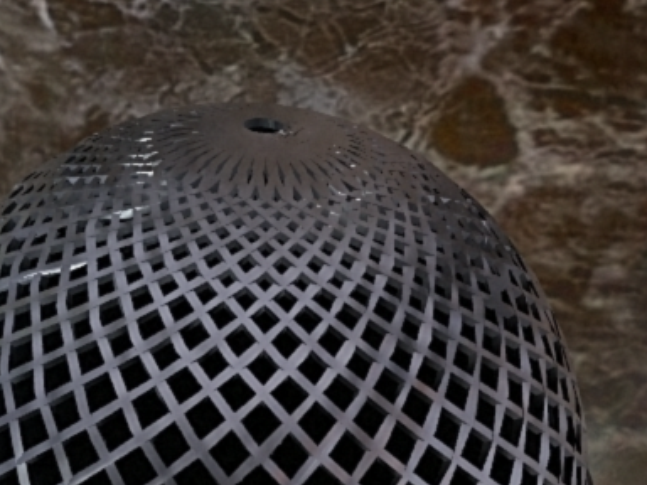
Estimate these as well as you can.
**Question:** What distance separates the spot at pixel <22, 26> from the camera?
**Answer:** 196 millimetres

**Question:** the spot at pixel <605, 113> or the spot at pixel <251, 147> nearer to camera
**Answer:** the spot at pixel <251, 147>

**Question:** what is distance of the spot at pixel <558, 101> to the camera
**Answer:** 199 millimetres

**Question:** Is the spot at pixel <112, 218> more than 29 millimetres from where the picture was taken?
**Answer:** yes

**Question:** Would you say the spot at pixel <464, 278> sits under 40 millimetres away from the camera?
**Answer:** no

